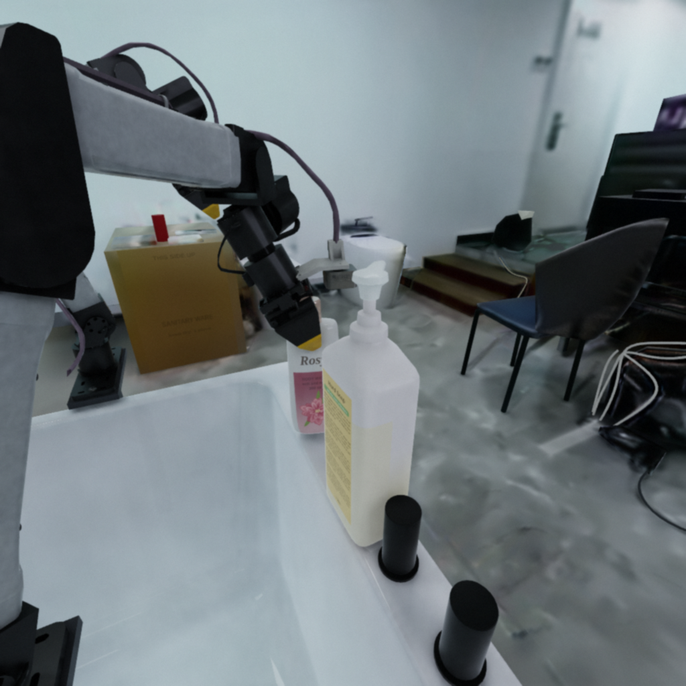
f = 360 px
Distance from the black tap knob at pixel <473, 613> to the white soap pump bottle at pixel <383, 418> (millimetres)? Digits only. 163
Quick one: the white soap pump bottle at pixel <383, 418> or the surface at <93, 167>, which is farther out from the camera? white soap pump bottle at pixel <383, 418>
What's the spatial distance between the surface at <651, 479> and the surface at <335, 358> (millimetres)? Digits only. 1452
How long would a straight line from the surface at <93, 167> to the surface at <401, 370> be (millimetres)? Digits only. 275
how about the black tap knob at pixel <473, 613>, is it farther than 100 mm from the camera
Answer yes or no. Yes.
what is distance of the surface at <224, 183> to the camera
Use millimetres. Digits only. 346
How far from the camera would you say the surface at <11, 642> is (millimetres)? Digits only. 209
